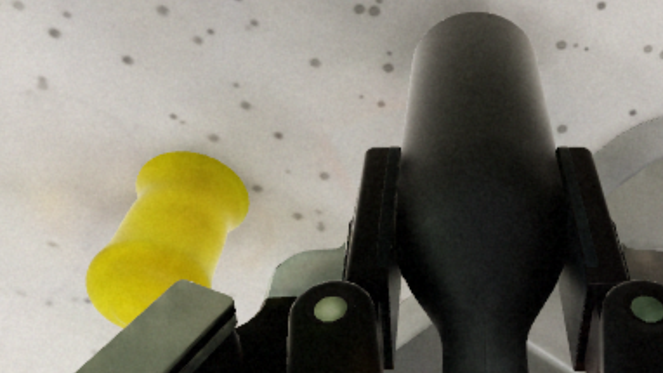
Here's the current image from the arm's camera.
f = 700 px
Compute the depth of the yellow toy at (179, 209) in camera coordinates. 20.8 centimetres
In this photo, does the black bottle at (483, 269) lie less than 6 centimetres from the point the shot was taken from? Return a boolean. False
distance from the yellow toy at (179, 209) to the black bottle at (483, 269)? 12.0 centimetres
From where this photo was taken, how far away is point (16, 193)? 24.3 centimetres
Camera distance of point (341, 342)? 9.5 centimetres
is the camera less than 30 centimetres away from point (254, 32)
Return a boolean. True
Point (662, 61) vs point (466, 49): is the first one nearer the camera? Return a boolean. False
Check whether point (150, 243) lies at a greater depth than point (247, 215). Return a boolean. False
